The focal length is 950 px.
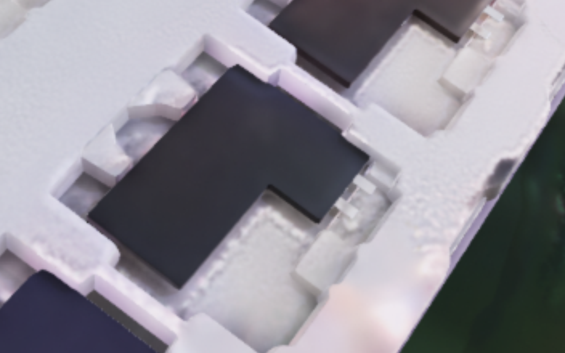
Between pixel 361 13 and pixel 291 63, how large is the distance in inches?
1.60

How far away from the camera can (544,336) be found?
16.71 inches

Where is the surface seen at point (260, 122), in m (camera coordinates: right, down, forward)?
(-0.007, -0.019, 0.327)

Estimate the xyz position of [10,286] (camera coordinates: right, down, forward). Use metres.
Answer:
(-0.082, 0.033, 0.289)

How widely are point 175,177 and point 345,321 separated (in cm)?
7.2

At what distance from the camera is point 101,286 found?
290 mm

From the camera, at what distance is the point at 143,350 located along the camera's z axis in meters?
0.283

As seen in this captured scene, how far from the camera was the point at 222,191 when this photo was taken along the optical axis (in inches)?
12.28

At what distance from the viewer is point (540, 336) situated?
16.69 inches

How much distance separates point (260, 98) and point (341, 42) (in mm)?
41

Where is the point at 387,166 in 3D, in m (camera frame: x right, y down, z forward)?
(0.036, -0.004, 0.328)

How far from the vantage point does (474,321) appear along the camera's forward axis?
42.1cm

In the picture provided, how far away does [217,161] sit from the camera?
1.039 feet

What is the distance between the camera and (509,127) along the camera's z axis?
0.342 meters

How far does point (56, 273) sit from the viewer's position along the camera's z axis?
0.943 feet

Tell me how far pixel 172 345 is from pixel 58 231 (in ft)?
0.162
